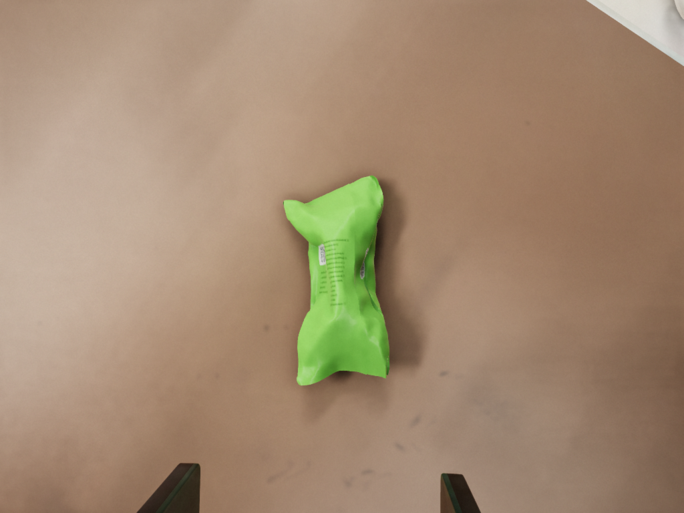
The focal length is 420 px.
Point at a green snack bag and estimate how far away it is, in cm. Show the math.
Location: (348, 254)
Opposite edges: (332, 191), (346, 370)
Size in the image = sqrt((346 - 332)**2 + (370 - 191)**2) = 180 px
Physical size ~ 11.4 cm
Depth = focal length * physical size / size in the image = 420 * 11.4 / 180 = 26.6 cm
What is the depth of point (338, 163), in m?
0.29
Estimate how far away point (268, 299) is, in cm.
28.5
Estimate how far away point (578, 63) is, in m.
0.29
